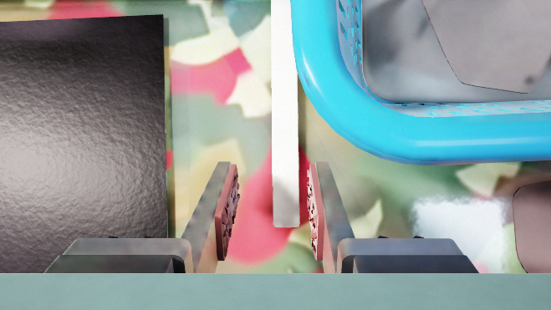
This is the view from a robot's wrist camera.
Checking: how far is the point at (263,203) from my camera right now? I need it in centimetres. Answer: About 17.4 centimetres from the camera.
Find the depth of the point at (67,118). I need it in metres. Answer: I'd estimate 0.177 metres.
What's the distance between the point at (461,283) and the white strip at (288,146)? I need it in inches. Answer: It comes to 4.4 inches.
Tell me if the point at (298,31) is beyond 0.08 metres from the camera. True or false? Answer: true
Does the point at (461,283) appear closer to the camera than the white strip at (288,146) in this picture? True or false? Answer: true
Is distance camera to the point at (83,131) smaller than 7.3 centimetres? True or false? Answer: false
